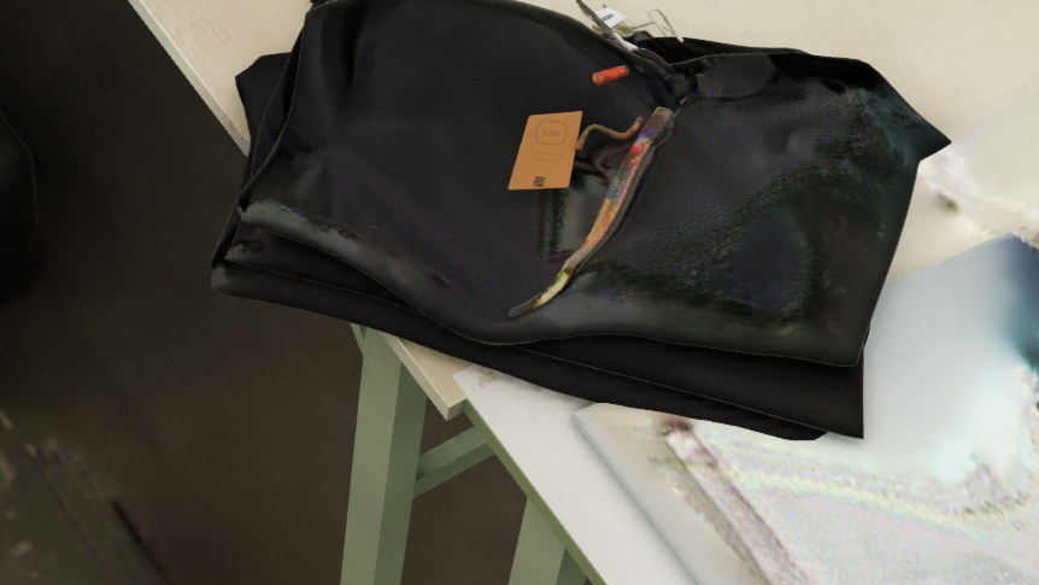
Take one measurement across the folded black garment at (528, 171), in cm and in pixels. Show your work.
True size: about 60.8 cm
Edge pixels: (268, 155), (912, 195)
Size in the image = sqrt((912 - 268)^2 + (195 - 155)^2) = 645 px
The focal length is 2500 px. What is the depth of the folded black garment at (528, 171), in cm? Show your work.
Depth = focal length * true size / size in the image = 2500 * 60.8 / 645 = 235.7 cm
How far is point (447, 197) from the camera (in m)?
2.334
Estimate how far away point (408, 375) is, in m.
2.512
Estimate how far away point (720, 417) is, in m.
2.306
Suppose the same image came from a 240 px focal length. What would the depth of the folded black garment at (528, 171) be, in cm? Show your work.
Depth = focal length * true size / size in the image = 240 * 60.8 / 645 = 22.6 cm
